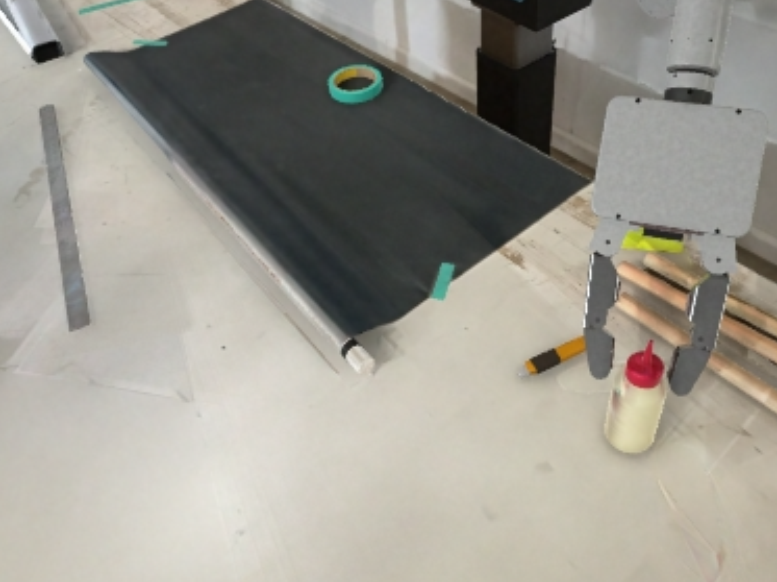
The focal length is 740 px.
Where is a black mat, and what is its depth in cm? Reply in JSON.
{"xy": [361, 217], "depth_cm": 108.8}
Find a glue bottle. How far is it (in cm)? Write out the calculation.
Pixel: (625, 434)
Edges: (608, 404), (660, 418)
Size in pixels = sqrt((660 - 608)^2 + (418 - 404)^2) = 54 px
True size: about 5.2 cm
Distance from the camera = focal length * true size / size in pixels = 740 * 5.2 / 54 = 71.3 cm
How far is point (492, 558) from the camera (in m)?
0.72
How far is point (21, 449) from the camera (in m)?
0.85
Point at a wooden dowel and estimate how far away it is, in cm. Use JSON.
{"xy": [738, 330], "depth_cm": 86.4}
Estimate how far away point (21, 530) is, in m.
0.78
